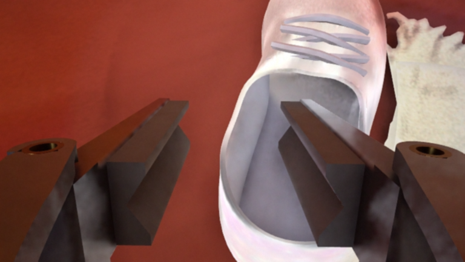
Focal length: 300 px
Calculate the tool-frame translation, excluding approach, that aligns the gripper with the spot at column 306, row 52. Give it in centimeters.
=> right: 3 centimeters, up: 3 centimeters
Calculate the tool-frame translation, excluding approach, that aligns the gripper with the spot at column 331, row 104. Give it in centimeters.
=> right: 5 centimeters, up: 0 centimeters
What distance along the pointing axis separates the jaws from the spot at column 244, row 133 in centimeters?
=> 1 centimeter
